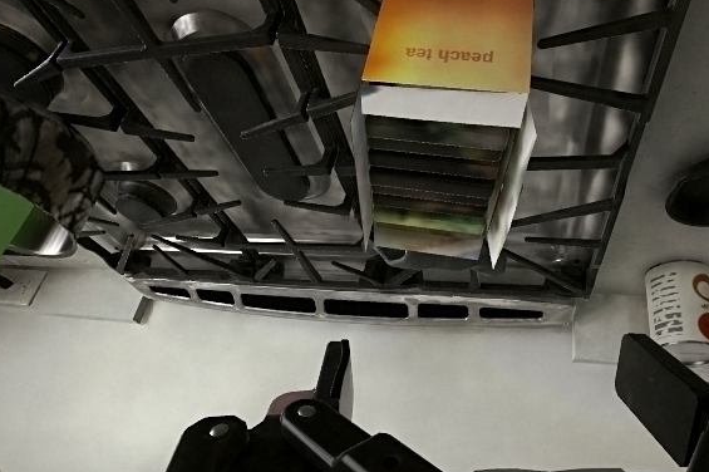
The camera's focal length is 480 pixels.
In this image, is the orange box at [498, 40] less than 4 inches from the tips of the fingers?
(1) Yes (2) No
2
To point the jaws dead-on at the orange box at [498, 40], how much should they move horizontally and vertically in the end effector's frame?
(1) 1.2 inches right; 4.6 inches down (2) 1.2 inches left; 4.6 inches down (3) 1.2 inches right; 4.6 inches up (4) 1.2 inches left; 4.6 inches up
3
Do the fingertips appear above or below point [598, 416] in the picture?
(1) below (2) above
2
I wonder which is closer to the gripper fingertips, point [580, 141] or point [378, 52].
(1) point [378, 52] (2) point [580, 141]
1
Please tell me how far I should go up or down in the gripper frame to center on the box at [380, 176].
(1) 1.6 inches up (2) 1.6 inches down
1
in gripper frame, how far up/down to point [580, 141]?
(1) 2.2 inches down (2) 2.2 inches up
2
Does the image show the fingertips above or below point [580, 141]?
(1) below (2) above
1
